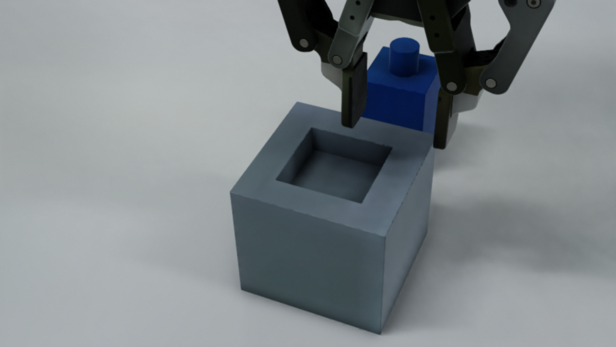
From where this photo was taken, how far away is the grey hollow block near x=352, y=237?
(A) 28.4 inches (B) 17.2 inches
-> B
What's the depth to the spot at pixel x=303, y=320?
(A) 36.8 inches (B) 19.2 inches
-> B
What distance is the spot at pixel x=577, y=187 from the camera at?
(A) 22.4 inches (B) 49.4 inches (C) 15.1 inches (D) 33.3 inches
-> A
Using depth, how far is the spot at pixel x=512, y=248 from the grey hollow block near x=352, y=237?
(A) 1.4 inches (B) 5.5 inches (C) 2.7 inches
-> B
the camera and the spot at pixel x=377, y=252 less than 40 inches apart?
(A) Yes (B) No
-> A
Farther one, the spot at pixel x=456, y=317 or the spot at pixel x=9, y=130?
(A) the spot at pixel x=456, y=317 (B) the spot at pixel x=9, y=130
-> B
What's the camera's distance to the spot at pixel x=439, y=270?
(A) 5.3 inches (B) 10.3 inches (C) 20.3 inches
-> C
